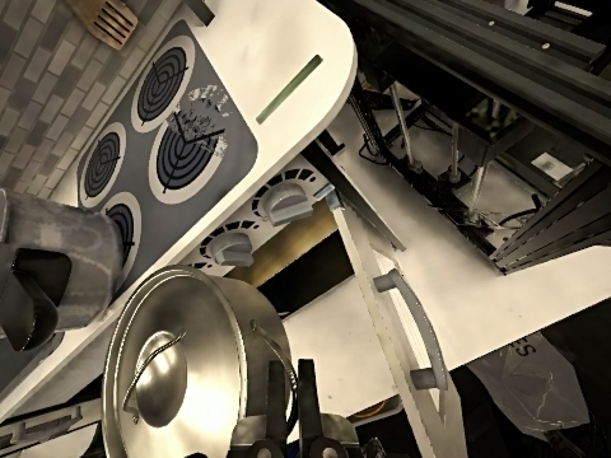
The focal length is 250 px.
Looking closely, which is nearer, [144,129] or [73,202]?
[144,129]

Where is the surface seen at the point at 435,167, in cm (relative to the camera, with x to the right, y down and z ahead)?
(29.7, -14.4, 62.9)

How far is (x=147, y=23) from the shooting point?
282 millimetres

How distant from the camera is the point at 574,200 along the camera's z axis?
19.6cm

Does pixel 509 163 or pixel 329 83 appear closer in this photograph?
pixel 329 83

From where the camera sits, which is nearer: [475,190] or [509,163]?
[475,190]

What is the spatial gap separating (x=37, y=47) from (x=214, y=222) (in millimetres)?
307

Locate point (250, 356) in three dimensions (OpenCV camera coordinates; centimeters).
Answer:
(-2.7, 6.0, 11.7)

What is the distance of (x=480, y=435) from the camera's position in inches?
45.78

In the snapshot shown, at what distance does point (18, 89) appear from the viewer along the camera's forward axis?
26.4 cm

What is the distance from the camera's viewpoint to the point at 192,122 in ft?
0.73

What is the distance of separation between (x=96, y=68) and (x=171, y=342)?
0.36 metres

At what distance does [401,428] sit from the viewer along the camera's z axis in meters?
1.28

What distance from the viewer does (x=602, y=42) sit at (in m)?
0.21

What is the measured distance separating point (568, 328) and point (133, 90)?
1.61 metres

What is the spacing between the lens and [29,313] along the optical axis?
121 mm

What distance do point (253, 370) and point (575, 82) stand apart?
21.3 centimetres

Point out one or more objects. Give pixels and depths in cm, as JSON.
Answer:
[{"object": "grey pot", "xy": [13, 252], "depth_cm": 15.4}, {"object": "brown wooden spatula", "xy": [92, 8], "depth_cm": 24.1}]
